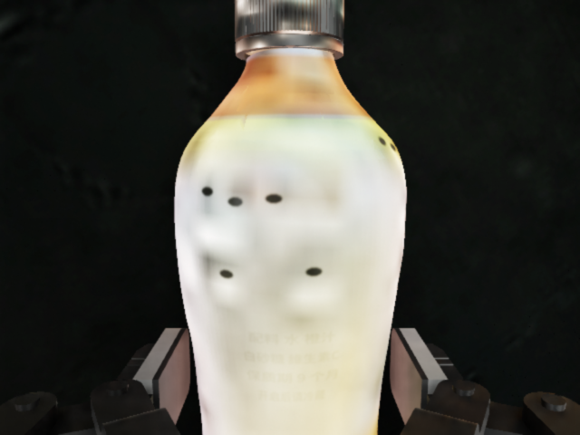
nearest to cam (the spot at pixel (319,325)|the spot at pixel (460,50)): The spot at pixel (319,325).
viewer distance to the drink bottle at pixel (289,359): 0.122 m.
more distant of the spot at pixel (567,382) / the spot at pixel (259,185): The spot at pixel (567,382).
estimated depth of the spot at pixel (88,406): 0.118 m.
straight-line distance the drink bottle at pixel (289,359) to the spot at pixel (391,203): 0.047 m.
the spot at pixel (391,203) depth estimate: 0.125 m.
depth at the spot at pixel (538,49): 0.202 m.
